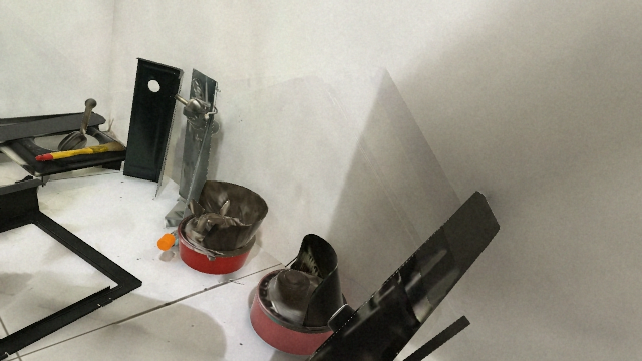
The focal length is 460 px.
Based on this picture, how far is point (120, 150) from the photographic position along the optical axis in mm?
930

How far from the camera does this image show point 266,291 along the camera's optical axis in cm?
65.8

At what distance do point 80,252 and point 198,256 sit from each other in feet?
0.579

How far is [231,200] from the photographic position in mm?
816

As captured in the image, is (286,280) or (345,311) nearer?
(345,311)

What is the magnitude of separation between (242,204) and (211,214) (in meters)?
0.068

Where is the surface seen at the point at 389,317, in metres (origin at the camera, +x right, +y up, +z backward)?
(0.076, -0.151, -0.503)

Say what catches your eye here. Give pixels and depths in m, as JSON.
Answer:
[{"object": "mini stove", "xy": [219, 251], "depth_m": 0.719}, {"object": "black bent metal panel", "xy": [143, 155], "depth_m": 0.927}]

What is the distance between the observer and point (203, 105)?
0.780m

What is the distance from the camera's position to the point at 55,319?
1.889 ft

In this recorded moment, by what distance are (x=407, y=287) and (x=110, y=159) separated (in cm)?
67.2

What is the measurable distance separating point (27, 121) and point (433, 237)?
874mm

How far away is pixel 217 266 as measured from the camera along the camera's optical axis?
72.8 cm

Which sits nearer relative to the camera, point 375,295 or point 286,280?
point 375,295

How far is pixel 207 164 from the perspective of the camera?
32.41 inches

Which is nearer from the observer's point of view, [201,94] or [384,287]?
[384,287]

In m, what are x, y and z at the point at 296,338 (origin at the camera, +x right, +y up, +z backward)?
(-0.033, -0.213, -0.616)

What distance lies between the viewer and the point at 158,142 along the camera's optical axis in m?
0.923
